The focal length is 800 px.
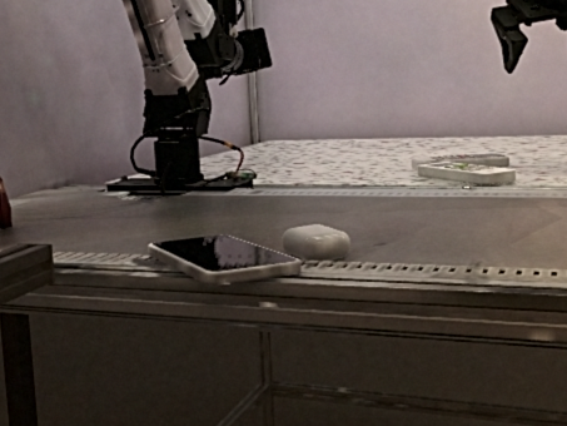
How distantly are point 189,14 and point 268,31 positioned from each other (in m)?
0.79

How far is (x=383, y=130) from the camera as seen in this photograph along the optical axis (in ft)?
5.89

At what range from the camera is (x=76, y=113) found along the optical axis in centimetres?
122.9

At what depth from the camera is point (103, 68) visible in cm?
129.5

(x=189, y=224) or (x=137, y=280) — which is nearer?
(x=137, y=280)

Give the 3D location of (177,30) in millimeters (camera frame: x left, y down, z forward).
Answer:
(141, -241, 1040)

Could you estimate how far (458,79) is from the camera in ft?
5.65

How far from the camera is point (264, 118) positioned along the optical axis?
6.193ft

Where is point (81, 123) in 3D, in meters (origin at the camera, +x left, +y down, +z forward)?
(0.319, -0.141, 1.242)

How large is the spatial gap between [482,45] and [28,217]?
1110mm

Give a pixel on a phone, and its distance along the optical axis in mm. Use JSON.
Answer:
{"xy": [240, 257], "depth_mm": 589}

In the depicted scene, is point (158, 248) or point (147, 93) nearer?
point (158, 248)

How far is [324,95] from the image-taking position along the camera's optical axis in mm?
1828

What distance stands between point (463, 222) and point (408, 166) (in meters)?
0.50

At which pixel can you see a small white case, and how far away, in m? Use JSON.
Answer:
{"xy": [332, 242], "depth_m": 0.630}

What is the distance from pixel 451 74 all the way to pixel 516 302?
129.2 cm

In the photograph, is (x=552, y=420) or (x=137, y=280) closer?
(x=137, y=280)

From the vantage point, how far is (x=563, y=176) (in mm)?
1070

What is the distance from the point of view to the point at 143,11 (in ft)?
3.24
